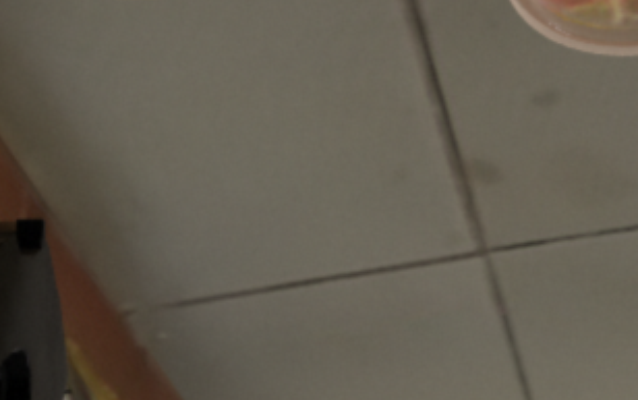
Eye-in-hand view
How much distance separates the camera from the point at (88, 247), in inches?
34.1 in

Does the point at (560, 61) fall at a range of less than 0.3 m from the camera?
No

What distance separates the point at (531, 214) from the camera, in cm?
85.8 cm

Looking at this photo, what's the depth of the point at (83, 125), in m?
0.773 m

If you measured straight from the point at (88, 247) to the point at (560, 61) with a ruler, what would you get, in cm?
29.5 cm

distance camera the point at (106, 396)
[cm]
88.8 cm

